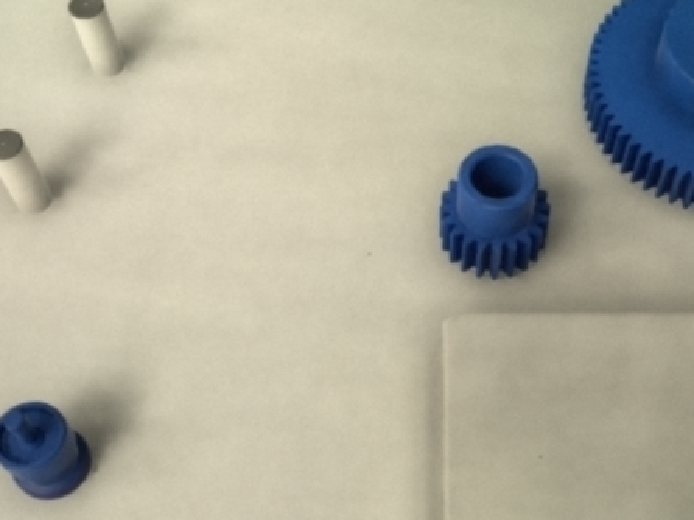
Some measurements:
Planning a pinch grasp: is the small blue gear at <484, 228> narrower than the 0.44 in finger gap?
no

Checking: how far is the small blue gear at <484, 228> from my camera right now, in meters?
~0.208 m

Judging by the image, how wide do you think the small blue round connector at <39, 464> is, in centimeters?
~1.4 cm

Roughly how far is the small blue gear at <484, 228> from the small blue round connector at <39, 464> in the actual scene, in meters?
~0.094 m

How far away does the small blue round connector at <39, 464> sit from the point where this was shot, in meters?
~0.185 m

